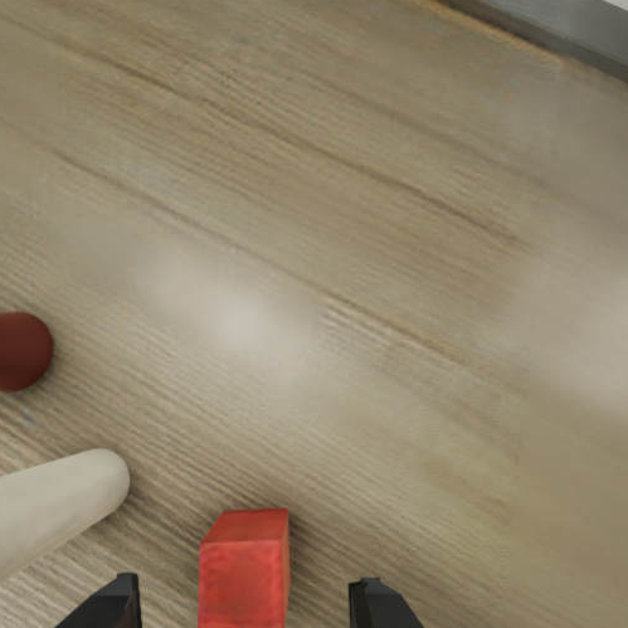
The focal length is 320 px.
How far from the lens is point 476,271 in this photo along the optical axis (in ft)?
0.514

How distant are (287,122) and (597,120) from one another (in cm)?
15.6

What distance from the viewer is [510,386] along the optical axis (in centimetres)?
14.5

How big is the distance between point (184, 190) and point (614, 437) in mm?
231

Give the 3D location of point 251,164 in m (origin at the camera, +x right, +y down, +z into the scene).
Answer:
(-0.032, -0.073, 0.169)

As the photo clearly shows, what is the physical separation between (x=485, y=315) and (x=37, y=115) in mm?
247

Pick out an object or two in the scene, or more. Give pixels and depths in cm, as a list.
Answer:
- pale cylinder [9, 525]: 8.0 cm
- red cube [244, 546]: 10.3 cm

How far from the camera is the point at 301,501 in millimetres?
133

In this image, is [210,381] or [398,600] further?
[210,381]

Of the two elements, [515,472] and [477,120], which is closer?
[515,472]

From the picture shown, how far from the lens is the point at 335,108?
0.576ft

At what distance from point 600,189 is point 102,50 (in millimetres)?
264

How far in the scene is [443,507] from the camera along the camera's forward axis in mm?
133

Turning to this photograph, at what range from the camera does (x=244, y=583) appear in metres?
0.100

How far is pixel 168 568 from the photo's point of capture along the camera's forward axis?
12.6cm

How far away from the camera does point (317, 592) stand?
0.125 metres

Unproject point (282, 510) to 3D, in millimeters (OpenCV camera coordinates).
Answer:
(-14, 85, 129)

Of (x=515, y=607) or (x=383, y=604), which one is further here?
(x=515, y=607)
